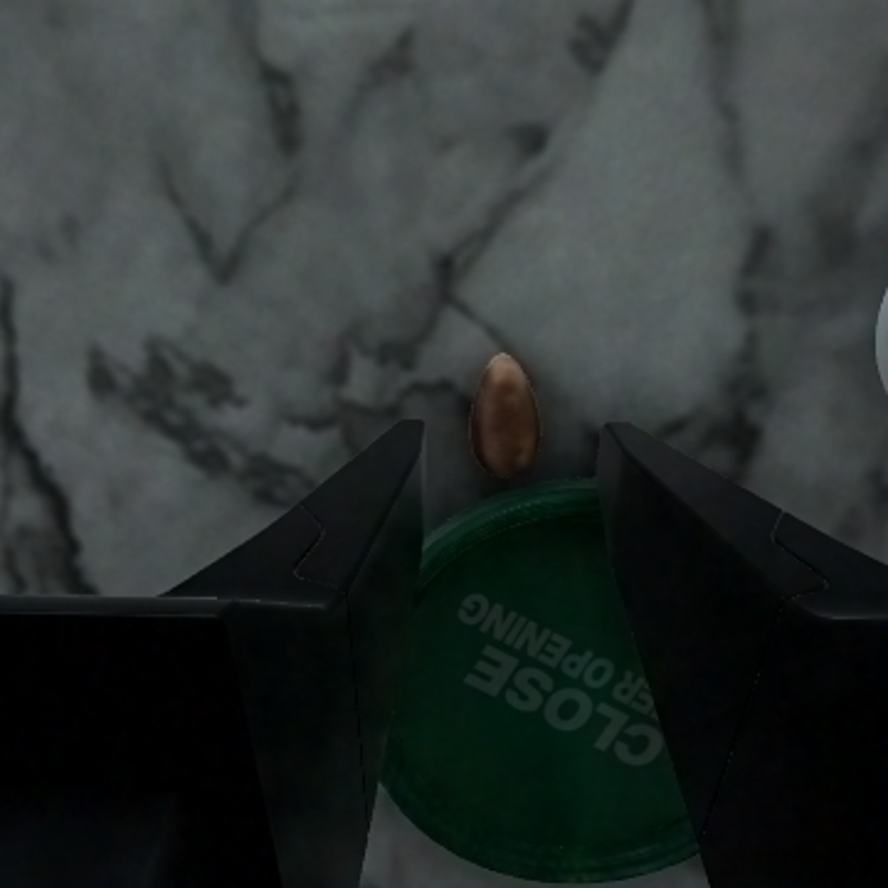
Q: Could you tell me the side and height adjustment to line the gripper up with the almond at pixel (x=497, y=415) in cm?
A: 0.2 centimeters to the left, 0.2 centimeters up.
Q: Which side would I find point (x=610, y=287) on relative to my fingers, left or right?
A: Right.
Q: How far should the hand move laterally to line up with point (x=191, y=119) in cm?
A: 5.4 centimeters to the left.
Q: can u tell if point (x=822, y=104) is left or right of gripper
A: Right.
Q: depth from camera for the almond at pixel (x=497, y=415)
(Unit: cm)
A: Approximately 11.7 centimeters.
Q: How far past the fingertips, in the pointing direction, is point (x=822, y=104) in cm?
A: Approximately 3.1 centimeters.
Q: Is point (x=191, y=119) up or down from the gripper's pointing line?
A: Up.
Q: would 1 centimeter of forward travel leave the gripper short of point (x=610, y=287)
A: Yes.
